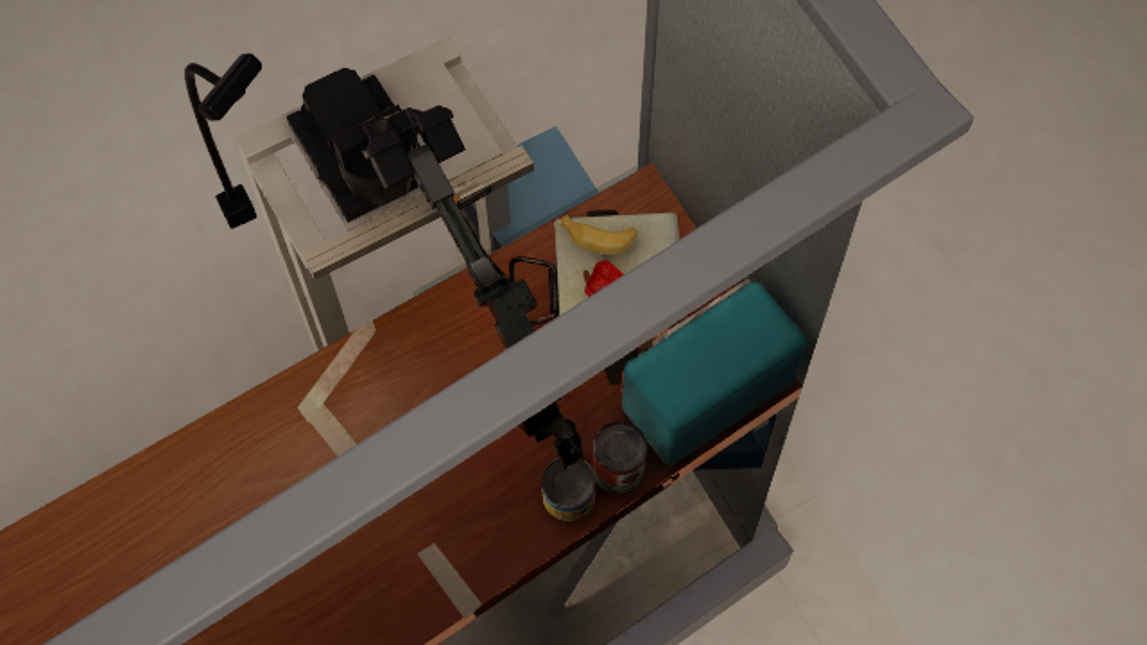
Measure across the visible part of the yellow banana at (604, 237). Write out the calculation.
Physical size ≈ 8.2 cm
Edge pixels: (568, 231), (632, 243)
Size in pixels = √((632 - 568)² + (243 - 231)²) = 65 px
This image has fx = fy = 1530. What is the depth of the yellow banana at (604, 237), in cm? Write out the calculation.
Depth = focal length × physical size / size in pixels = 1530 × 8.2 / 65 = 193.0 cm
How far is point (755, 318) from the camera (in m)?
1.860
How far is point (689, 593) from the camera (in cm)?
252.2
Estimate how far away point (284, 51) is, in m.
3.111
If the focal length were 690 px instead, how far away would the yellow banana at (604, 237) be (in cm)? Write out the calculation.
Depth = focal length × physical size / size in pixels = 690 × 8.2 / 65 = 87.0 cm
